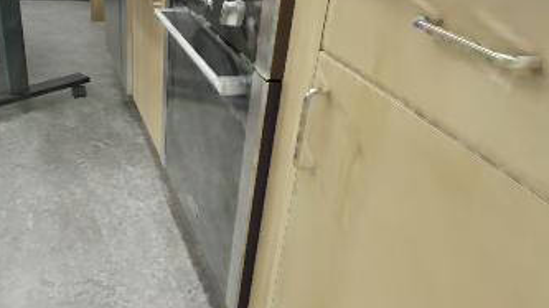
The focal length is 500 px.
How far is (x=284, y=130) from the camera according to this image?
708mm

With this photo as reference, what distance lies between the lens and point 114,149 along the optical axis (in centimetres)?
167.9

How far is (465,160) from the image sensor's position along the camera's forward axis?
411 mm

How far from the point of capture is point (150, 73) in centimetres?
148.4

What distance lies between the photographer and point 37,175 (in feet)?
4.852

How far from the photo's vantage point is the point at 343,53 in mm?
558

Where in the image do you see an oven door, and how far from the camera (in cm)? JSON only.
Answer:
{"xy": [201, 162], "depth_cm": 100.7}

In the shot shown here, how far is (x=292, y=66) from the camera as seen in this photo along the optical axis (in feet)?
2.198

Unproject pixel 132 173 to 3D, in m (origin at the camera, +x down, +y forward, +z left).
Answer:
(0.062, 1.558, 0.446)

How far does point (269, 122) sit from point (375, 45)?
9.80 inches

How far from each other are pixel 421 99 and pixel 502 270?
157mm

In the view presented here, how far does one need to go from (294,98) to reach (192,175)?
0.475 metres

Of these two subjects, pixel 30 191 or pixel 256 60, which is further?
pixel 30 191

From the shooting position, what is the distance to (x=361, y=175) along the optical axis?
1.782 feet

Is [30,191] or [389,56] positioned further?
[30,191]

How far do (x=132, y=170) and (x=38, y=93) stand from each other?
573mm

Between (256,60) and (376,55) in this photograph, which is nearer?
(376,55)

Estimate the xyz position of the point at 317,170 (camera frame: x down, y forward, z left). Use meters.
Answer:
(0.020, 0.630, -0.053)
